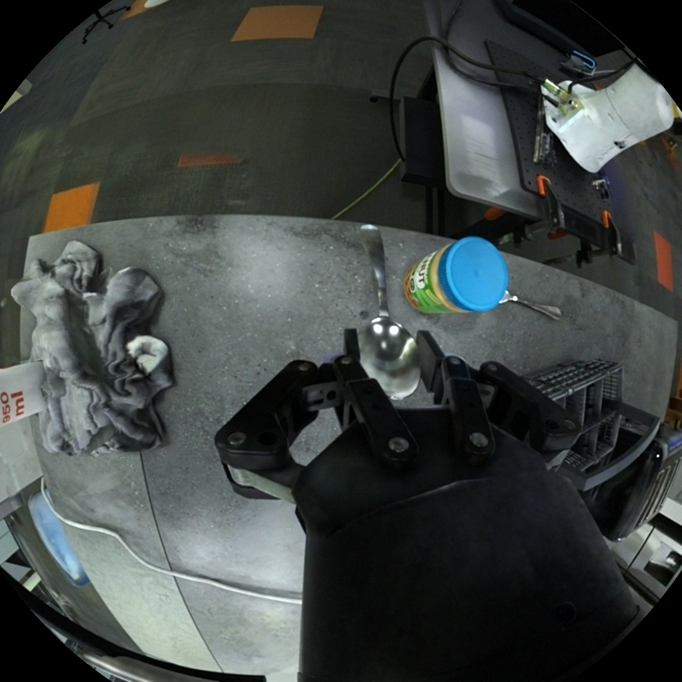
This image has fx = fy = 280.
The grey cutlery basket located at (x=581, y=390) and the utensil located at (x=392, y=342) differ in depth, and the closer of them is the utensil.
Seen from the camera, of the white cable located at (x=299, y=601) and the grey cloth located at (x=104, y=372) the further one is the white cable.
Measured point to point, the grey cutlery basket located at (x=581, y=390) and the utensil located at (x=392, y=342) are 33.9 centimetres apart.
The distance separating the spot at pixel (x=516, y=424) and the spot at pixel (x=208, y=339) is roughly 35.7 centimetres.
